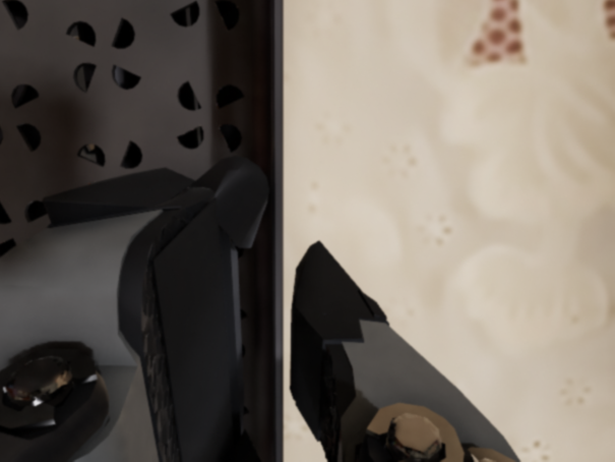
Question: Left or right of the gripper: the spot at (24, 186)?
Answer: left

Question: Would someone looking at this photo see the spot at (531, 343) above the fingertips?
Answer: No.

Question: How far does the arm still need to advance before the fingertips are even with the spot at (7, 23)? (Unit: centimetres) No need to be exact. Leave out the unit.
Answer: 2

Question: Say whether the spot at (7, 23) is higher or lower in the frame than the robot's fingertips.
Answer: Higher.

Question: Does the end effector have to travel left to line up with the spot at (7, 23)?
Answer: Yes.

